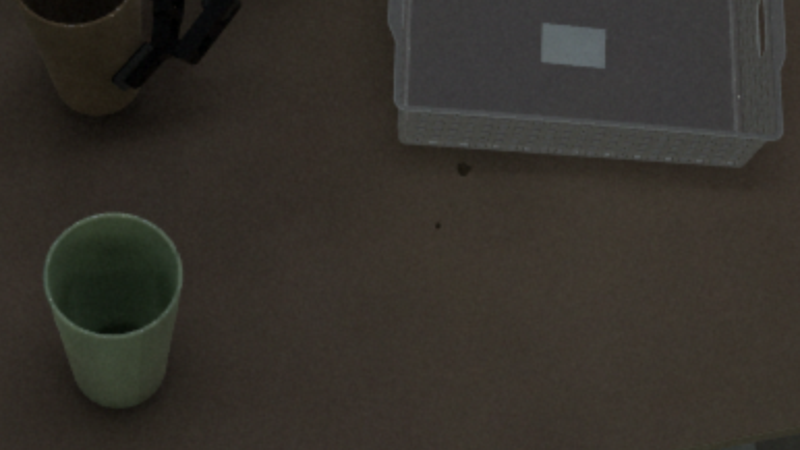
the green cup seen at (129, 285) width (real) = 8 cm
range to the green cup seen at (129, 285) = 143 cm
